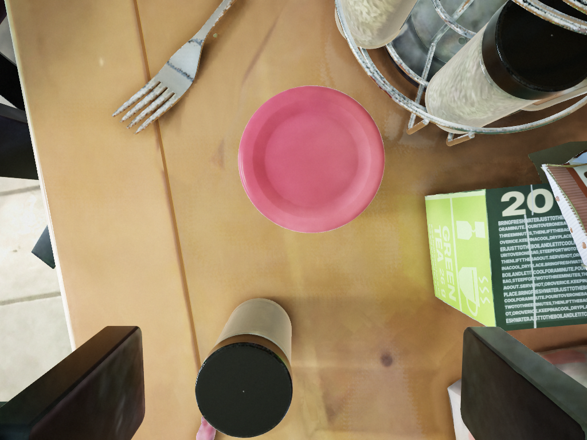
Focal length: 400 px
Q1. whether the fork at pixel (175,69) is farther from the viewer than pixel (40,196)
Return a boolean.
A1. false

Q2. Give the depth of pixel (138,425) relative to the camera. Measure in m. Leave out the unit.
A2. 0.084

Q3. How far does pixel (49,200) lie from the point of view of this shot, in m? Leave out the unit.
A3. 0.269

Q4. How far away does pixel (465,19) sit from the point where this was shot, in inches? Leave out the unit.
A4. 10.0

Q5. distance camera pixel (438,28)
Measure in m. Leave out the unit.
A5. 0.254

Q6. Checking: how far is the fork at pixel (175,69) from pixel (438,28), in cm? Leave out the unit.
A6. 17.0

